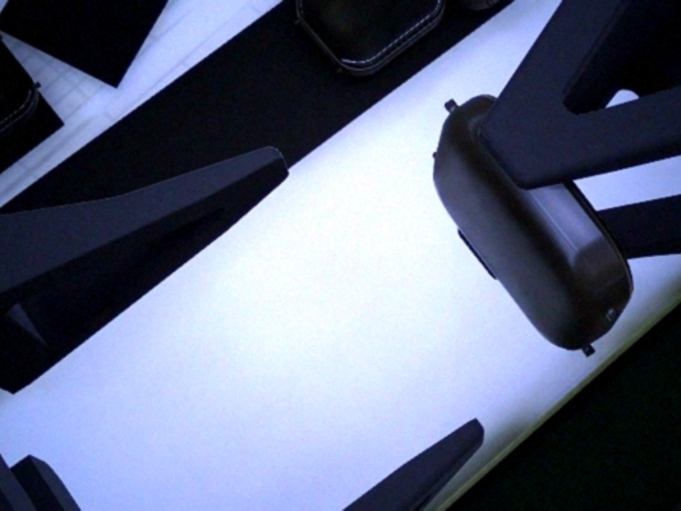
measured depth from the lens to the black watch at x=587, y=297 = 30.5 centimeters
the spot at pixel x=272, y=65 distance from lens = 62.5 centimeters
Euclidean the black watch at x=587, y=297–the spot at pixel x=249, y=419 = 30.3 centimeters
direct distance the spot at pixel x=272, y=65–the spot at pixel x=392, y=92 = 4.5 centimeters
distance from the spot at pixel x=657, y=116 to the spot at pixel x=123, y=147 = 34.1 centimeters
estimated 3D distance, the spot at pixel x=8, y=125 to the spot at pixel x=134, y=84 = 5.0 centimeters
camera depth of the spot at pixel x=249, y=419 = 59.4 centimeters
